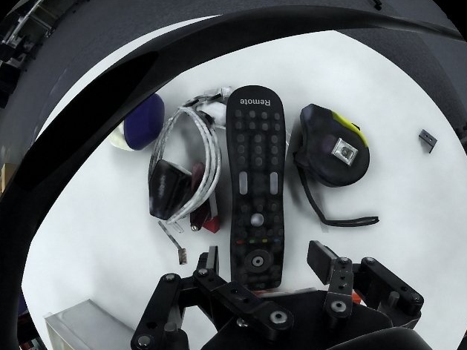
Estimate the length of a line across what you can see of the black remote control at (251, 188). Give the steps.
Physical size ≈ 4.4 cm
Edge pixels: (231, 188), (283, 188)
Apparent size = 283 − 231 = 52 px
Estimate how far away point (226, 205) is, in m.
0.213
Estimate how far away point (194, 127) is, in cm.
22.1
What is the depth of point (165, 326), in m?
0.065
